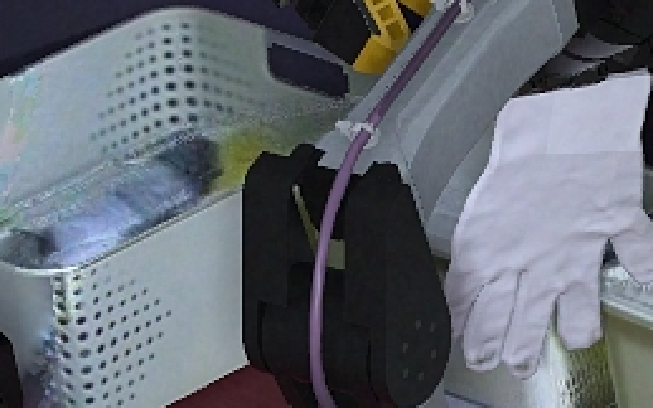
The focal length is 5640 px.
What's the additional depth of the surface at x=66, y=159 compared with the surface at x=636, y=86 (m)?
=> 0.59
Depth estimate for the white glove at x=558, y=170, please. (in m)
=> 3.32
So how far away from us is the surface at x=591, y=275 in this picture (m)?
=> 3.39
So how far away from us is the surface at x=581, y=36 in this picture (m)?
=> 3.01
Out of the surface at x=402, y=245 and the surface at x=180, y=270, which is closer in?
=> surface at x=402, y=245
